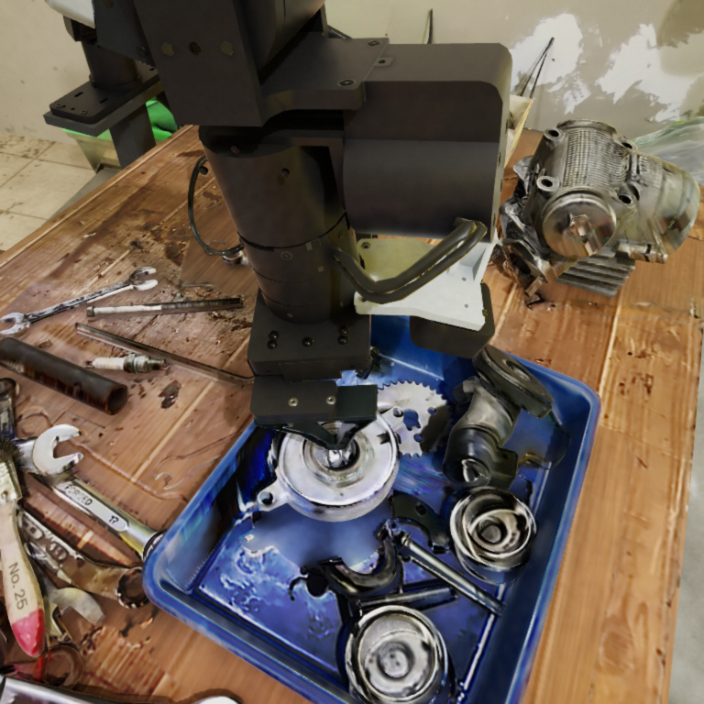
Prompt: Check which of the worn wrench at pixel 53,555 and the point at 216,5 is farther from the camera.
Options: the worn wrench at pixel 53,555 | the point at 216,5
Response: the worn wrench at pixel 53,555

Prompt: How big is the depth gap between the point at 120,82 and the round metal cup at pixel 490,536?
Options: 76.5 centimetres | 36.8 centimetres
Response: 36.8 centimetres

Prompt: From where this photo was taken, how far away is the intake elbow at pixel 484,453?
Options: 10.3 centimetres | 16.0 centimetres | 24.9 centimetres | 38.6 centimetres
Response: 38.6 centimetres

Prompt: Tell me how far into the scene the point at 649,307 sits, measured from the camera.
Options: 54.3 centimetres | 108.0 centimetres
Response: 54.3 centimetres

